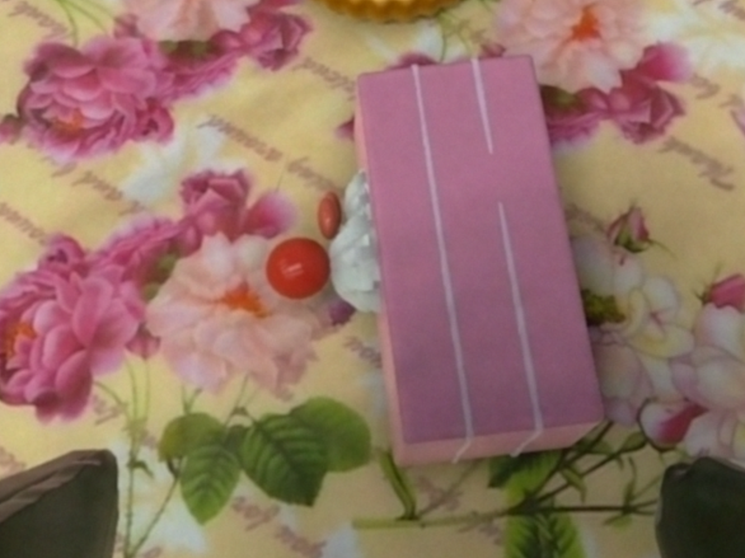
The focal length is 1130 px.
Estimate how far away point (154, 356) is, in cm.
21.0
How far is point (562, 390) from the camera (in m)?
0.176
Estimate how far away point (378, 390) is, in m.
0.205
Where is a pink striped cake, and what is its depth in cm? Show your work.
Location: (423, 239)
Opposite edges: (380, 71), (457, 459)
Size in the image = √((457 − 380)² + (459 − 71)²) = 396 px
True size ≈ 6.7 cm
Distance = focal length × true size / size in the image = 1130 × 6.7 / 396 = 19.1 cm
